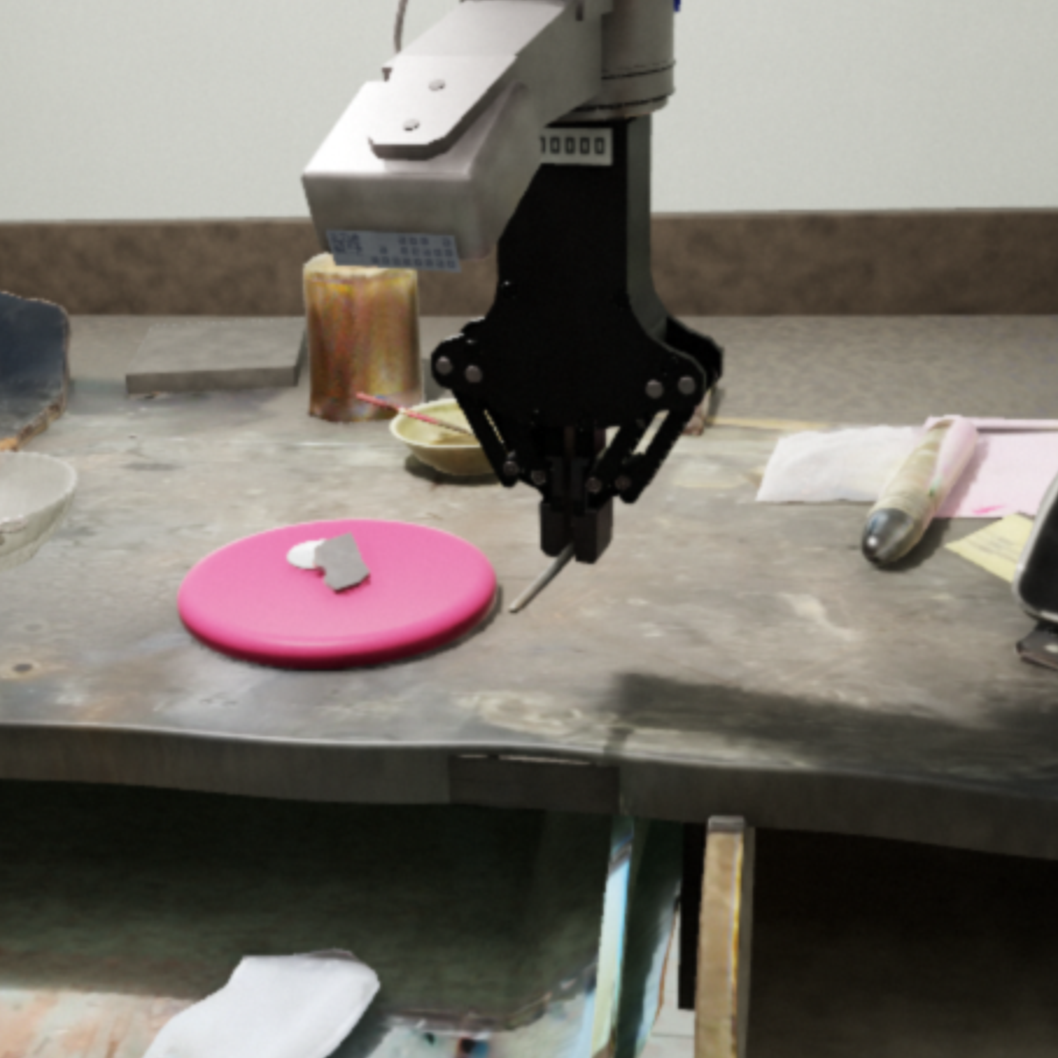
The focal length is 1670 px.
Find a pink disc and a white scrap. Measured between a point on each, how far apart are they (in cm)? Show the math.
Pink disc: at (381, 616), depth ≈ 61.4 cm
White scrap: at (276, 1042), depth ≈ 53.0 cm
Offset across the image ≈ 13.5 cm
Depth offset = 61.4 − 53.0 = 8.4 cm
Total distance = √(offset across the image² + depth offset²) = √(13.5² + 8.4²) = 15.9 cm
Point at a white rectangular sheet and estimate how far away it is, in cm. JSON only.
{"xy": [835, 457], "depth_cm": 74.2}
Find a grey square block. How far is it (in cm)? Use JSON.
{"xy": [196, 357], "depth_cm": 93.3}
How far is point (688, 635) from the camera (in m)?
0.605
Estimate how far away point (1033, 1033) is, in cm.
55.8
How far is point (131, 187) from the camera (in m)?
1.446
